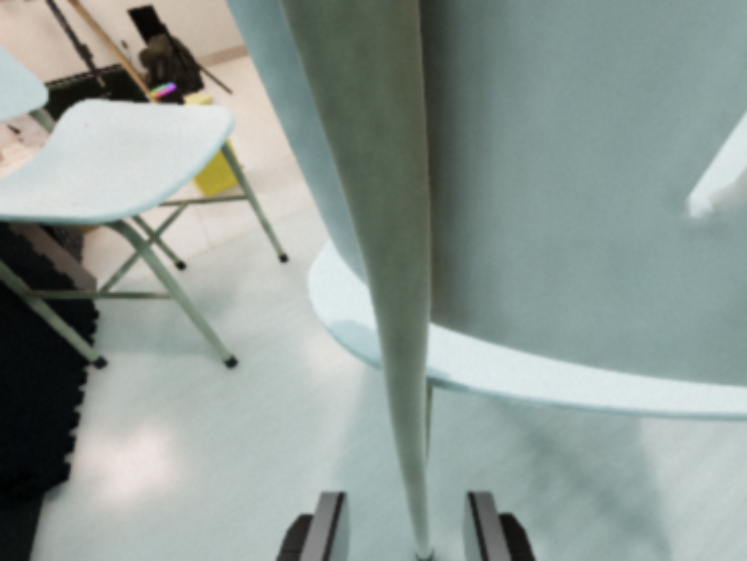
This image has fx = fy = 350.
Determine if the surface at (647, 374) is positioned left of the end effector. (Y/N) N
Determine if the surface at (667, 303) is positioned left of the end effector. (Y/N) N
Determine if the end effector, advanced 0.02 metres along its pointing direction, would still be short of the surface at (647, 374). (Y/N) Y
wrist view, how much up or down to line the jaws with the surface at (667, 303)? Move 0.061 metres up.
